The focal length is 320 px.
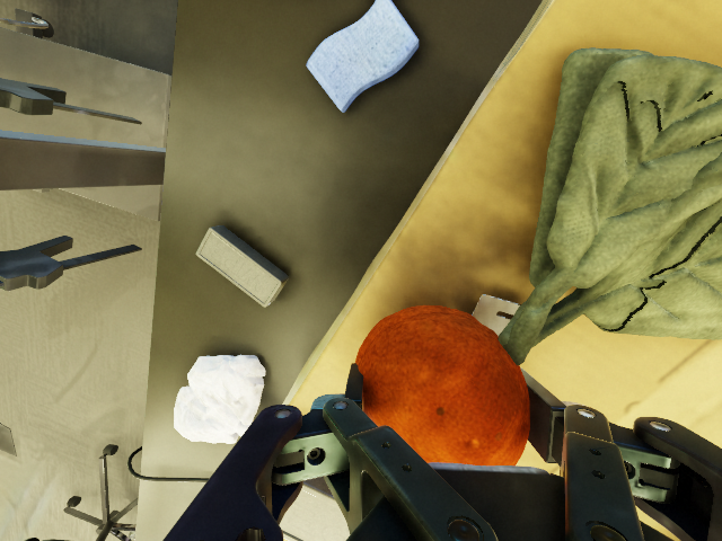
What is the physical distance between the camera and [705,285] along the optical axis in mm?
126

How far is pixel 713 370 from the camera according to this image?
0.504ft

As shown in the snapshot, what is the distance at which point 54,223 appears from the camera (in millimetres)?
1428

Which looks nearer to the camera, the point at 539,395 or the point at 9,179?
the point at 539,395

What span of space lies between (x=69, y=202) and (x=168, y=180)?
1342 millimetres

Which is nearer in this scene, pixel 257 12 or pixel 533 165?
pixel 533 165

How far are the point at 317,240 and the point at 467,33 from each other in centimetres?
29.6

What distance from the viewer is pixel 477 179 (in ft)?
0.498

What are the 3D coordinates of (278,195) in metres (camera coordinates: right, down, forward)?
(-0.114, -0.103, 0.443)

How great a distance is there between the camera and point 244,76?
16.03 inches

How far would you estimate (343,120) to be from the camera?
0.400 m

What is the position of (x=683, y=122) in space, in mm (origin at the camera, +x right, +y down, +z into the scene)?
(108, -50, 109)

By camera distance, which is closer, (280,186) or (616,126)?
(616,126)

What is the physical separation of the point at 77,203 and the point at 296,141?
1.481 m

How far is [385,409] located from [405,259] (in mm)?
75

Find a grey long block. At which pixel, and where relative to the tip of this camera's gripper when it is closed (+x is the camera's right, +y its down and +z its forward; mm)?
(231, 251), offset (-214, -79, 286)

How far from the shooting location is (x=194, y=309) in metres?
0.522

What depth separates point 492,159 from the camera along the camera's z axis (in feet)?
0.486
